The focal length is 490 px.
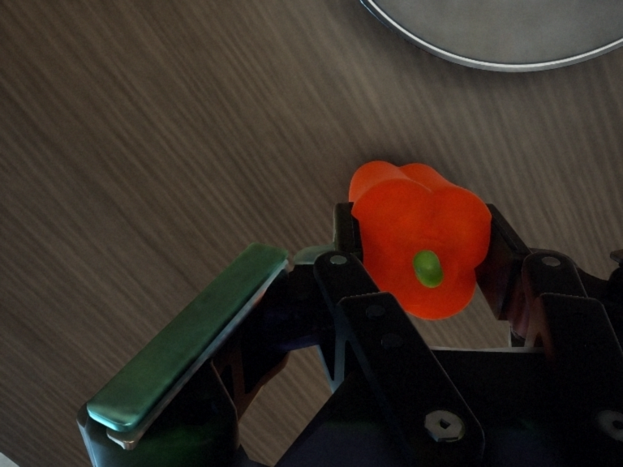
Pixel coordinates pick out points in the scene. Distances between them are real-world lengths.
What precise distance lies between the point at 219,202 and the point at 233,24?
0.068 m

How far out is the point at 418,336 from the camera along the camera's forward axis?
92mm

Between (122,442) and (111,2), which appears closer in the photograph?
(122,442)

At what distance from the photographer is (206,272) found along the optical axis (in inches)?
8.63

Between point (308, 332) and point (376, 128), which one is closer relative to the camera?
point (308, 332)

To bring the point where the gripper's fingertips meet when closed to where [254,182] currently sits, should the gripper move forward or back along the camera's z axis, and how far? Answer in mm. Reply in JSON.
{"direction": "forward", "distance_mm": 29}

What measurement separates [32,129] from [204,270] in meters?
0.087

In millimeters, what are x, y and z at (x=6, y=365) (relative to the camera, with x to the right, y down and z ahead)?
(-151, 65, 245)

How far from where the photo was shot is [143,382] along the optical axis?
0.081 m

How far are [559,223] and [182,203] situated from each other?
15.7cm

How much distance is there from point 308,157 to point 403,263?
68mm

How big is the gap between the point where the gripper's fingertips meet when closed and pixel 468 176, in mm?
44

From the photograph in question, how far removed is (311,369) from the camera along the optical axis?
24.3cm

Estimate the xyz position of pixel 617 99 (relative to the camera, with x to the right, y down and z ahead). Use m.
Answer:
(0.113, -0.050, 0.183)

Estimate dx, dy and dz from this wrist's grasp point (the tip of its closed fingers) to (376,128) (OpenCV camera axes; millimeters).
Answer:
(-9, -38, 19)

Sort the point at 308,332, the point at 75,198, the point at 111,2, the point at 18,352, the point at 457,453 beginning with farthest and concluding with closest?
the point at 18,352
the point at 75,198
the point at 111,2
the point at 308,332
the point at 457,453

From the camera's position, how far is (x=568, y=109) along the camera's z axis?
185 mm

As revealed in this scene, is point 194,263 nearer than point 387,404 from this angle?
No

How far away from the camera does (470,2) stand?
162 mm

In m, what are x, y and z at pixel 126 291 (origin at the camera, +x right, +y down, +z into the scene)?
(-0.084, 0.026, 0.224)

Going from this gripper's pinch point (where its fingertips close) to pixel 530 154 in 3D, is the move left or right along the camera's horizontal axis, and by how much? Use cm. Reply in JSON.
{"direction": "right", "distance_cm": 5.1}

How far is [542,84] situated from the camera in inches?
7.14

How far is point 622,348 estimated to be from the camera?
0.120 m

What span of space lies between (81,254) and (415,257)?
0.503 feet

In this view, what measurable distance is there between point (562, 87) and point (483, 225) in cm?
7.5

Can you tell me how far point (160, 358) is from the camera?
0.086 meters

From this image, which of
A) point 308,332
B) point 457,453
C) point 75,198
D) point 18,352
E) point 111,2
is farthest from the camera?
point 18,352
